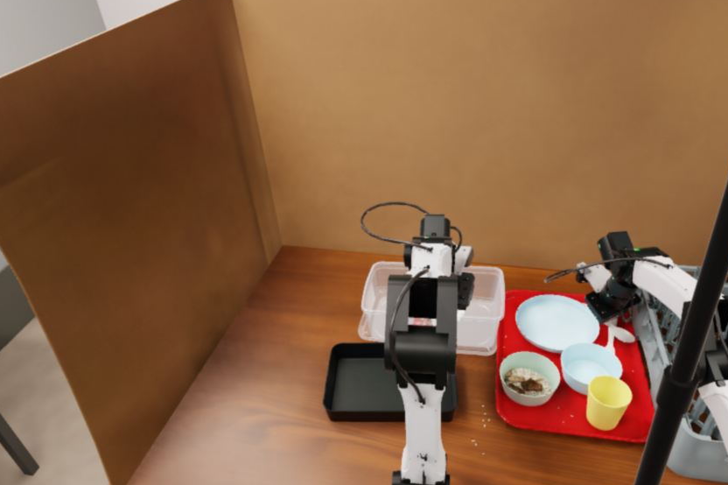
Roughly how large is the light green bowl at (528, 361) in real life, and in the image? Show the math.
Physical size ≈ 11.6 cm
Opposite edges: (501, 379), (559, 379)
Size in the image = 559 - 501 = 58 px
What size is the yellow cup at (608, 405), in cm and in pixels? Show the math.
Physical size ≈ 10.1 cm
Opposite edges: (607, 430), (611, 376)
Size in the image = √((611 - 607)² + (430 - 376)²) = 54 px
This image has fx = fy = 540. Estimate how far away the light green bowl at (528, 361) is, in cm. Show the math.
Depth = focal length · physical size / size in the image = 540 · 11.6 / 58 = 108.0 cm
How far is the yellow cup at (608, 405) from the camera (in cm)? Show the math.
Depth = focal length · physical size / size in the image = 540 · 10.1 / 54 = 101.0 cm
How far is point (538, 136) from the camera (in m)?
1.254
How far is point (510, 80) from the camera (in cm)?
119.7
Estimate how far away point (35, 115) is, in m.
0.760
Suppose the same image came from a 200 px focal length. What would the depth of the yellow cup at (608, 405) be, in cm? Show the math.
Depth = focal length · physical size / size in the image = 200 · 10.1 / 54 = 37.4 cm
